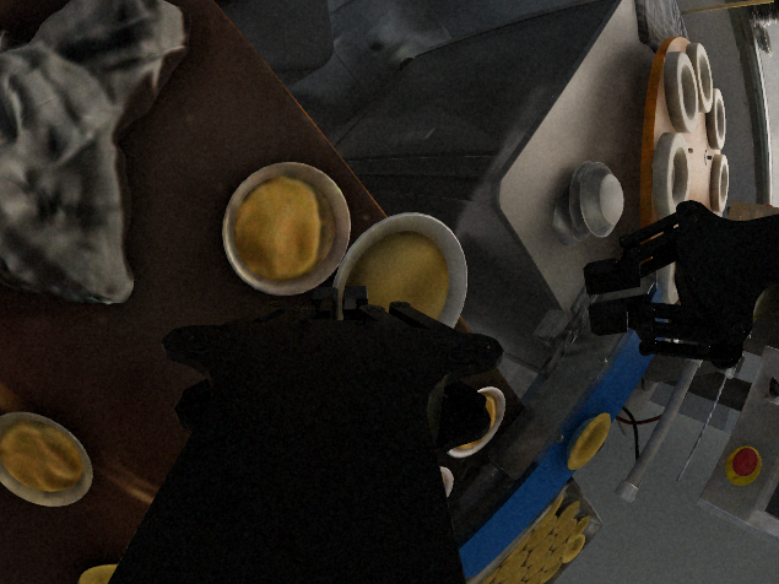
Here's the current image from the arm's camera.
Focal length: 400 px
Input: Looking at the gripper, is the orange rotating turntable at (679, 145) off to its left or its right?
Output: Right, I think.
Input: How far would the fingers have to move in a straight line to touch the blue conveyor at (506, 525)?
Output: My estimate: 380 mm.
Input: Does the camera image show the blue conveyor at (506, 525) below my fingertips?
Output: Yes.
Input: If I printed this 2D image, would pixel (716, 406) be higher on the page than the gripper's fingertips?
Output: No.
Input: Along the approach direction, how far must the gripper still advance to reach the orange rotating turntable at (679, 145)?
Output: About 203 mm.
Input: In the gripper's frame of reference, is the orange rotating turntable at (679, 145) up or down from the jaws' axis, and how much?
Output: Around 102 mm up, I think.
